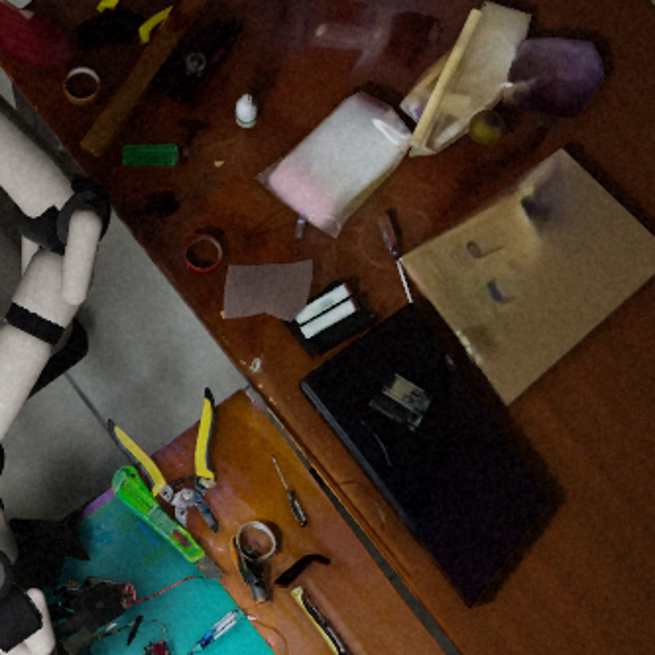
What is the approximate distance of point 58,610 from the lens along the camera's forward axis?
400.4 centimetres

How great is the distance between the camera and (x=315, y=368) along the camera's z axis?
4157mm

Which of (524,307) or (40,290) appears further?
(524,307)

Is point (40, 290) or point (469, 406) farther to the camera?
point (469, 406)

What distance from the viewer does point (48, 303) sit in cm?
389.9

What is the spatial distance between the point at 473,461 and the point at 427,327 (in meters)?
0.163

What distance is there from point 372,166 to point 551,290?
25.0 centimetres

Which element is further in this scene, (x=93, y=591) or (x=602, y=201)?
(x=602, y=201)

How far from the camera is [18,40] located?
4259mm

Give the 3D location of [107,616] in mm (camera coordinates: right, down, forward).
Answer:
(-232, 305, 3877)

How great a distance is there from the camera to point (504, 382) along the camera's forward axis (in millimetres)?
4171

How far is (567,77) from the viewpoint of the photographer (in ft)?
13.964

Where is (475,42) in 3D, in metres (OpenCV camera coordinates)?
(0.171, -0.331, 4.269)

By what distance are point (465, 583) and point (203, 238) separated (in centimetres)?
50.1

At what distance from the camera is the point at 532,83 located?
4254 millimetres

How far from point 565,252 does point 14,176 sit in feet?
2.357

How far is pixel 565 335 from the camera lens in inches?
164.77
